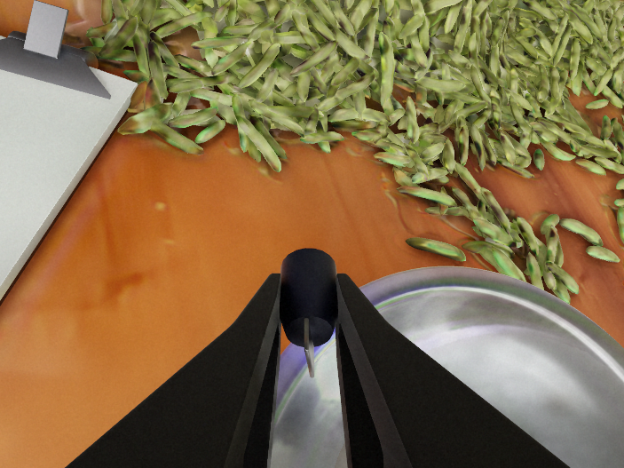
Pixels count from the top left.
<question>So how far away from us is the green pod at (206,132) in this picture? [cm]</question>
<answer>Approx. 29.4 cm</answer>
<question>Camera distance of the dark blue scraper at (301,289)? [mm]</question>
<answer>Approx. 106 mm</answer>
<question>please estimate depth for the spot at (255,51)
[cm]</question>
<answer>Approx. 31.5 cm</answer>
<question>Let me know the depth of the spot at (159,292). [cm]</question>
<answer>Approx. 24.5 cm</answer>
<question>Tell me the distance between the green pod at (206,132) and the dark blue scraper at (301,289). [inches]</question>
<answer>Approx. 8.8 in</answer>
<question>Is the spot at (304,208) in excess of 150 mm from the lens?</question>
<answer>Yep</answer>
